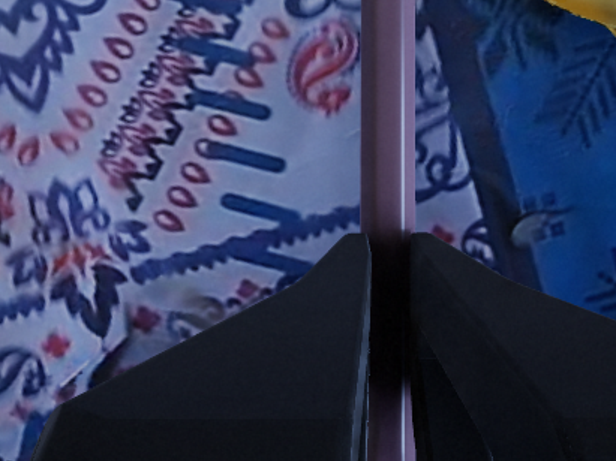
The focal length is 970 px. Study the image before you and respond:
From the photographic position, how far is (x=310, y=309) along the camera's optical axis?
86 mm

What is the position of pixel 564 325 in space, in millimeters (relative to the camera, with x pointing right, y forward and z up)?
(21, 80, -8)

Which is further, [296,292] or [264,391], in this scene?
[296,292]

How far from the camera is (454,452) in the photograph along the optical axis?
0.375 feet

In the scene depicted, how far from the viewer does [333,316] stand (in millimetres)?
84

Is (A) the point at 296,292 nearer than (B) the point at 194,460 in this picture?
No

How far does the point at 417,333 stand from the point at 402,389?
1.2 centimetres

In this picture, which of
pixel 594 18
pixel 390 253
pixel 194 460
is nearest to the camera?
pixel 194 460

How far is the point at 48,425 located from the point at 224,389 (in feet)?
0.037

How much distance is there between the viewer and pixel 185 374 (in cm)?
6.7

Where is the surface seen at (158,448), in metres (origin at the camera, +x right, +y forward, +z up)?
(-0.009, 0.056, -0.013)

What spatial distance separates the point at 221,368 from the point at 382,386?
6.5 cm

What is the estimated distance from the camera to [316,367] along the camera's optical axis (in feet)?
0.226

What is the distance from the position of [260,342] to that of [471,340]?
20 millimetres

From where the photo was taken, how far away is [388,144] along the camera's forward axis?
0.130m

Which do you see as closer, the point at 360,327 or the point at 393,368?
the point at 360,327

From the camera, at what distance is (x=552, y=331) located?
78mm

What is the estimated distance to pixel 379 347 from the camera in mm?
131

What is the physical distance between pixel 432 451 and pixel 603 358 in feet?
0.156

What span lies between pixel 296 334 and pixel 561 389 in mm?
23

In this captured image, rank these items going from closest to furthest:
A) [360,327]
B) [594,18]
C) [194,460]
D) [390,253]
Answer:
1. [194,460]
2. [360,327]
3. [390,253]
4. [594,18]

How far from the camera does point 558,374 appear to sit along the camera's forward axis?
6.6 centimetres

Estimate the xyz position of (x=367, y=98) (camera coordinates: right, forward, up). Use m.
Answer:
(0.008, 0.131, 0.018)
